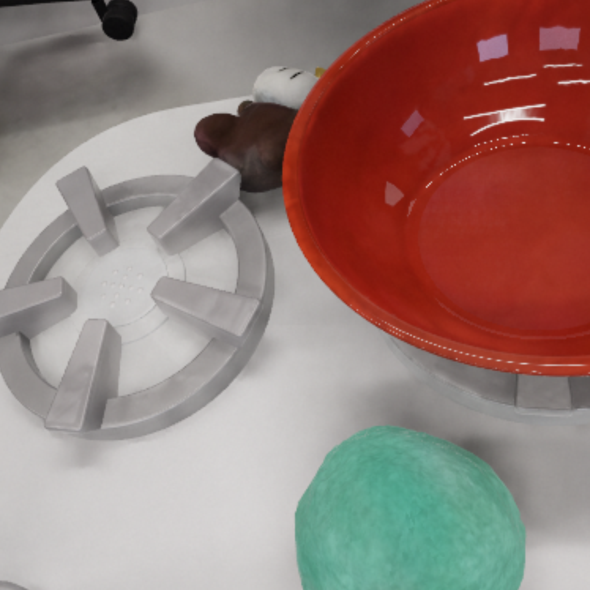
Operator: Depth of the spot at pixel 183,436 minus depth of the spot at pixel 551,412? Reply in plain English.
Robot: Roughly 5.1 centimetres farther from the camera.
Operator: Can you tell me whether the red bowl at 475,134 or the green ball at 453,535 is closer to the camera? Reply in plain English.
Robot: The closer one is the green ball.
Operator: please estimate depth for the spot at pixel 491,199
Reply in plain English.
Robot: Maybe 28.3 centimetres.
